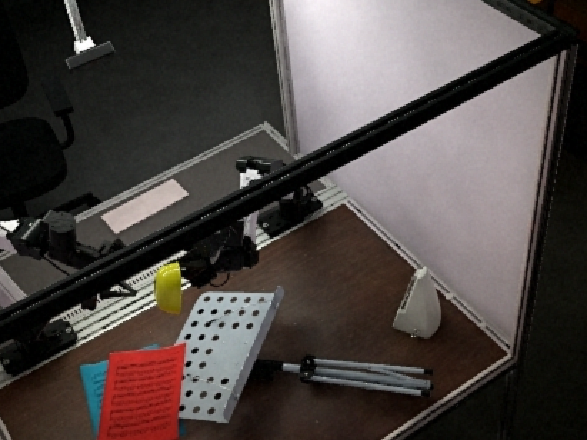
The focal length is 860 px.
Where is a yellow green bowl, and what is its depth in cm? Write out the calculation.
Pixel: (169, 289)
Edge pixels: (167, 264), (167, 312)
Size in the image = 312 - 264 = 48 px
True size: about 10.5 cm
Depth = focal length * true size / size in the image = 860 * 10.5 / 48 = 188.1 cm
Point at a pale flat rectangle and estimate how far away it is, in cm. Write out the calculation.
Pixel: (136, 207)
Edge pixels: (108, 225), (181, 187)
Size in the image = sqrt((181 - 108)^2 + (225 - 187)^2) = 82 px
True size: about 25.9 cm
Depth = focal length * true size / size in the image = 860 * 25.9 / 82 = 271.6 cm
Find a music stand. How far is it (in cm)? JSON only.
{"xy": [233, 356], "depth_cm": 216.6}
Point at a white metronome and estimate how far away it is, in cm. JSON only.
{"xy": [424, 326], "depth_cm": 221.4}
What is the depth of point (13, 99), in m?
3.431
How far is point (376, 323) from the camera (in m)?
2.288
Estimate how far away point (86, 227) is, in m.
2.630
